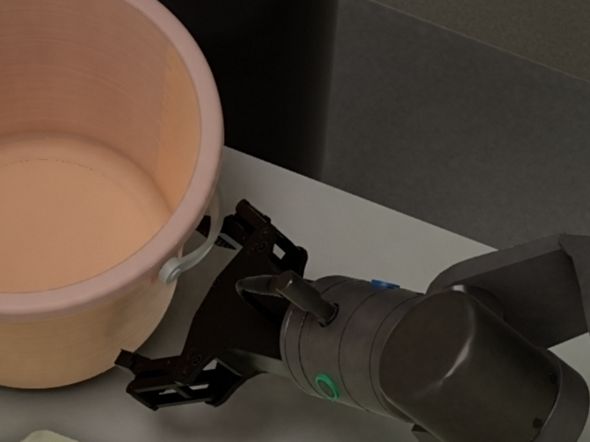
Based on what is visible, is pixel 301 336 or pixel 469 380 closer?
pixel 469 380

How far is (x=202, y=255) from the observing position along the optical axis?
4.630ft

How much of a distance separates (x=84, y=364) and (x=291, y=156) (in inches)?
11.68

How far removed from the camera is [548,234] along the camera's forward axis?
2105 mm

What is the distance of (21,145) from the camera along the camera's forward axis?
1.569 metres

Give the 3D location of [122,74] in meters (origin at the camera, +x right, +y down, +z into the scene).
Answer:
(-0.088, -0.075, 1.492)

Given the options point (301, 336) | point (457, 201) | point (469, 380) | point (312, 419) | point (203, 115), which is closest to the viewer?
point (469, 380)

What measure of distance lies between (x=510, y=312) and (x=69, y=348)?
0.272 m

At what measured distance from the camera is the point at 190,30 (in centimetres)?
157.2

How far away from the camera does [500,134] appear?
7.018ft

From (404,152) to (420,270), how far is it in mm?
584

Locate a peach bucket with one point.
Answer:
[67,230]

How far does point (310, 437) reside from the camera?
4.947ft

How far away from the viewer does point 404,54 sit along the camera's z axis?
216.6 cm

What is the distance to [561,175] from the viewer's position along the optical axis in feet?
6.976

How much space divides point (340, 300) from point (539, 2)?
1209 mm

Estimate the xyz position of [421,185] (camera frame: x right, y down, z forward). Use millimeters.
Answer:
(92, -26, 2119)

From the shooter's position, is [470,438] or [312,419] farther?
[312,419]
